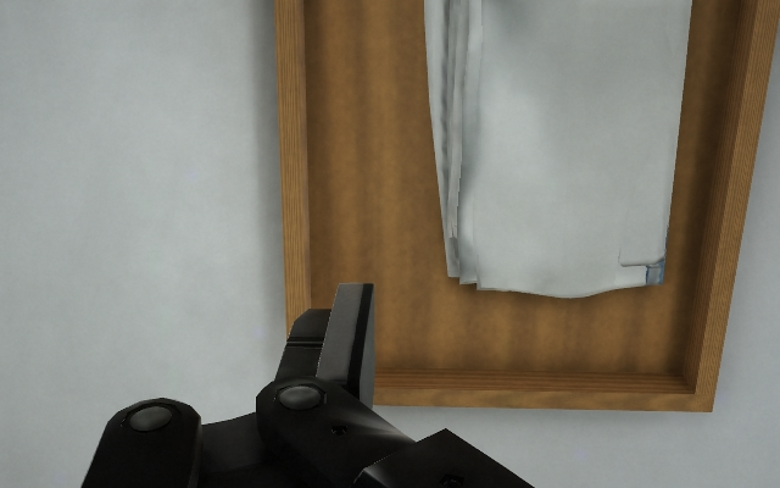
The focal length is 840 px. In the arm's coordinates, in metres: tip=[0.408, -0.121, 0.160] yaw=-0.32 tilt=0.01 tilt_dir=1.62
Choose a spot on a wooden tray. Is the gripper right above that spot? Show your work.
Wooden tray: pixel (720, 288)
Spot straight below the gripper: (507, 137)
Error right in the image ≈ 0.083 m
Error up in the image ≈ -0.056 m
Image right, in the arm's axes = (cos(yaw), sin(yaw)) = (cos(-0.32), sin(-0.32)) = (0.949, -0.315)
Image up, in the arm's axes = (-sin(yaw), cos(yaw)) = (0.315, 0.949)
Move = error right * image right + error up * image up = 0.083 * (0.949, -0.315) + (-0.056) * (0.315, 0.949) = (0.061, -0.079) m
Goal = tip + move = (0.408, -0.121) + (0.061, -0.079) = (0.469, -0.200) m
Distance to move = sqrt(0.061^2 + (-0.079)^2) = 0.100 m
Lined up (within 0.02 m)? 0.100 >= 0.02, so no
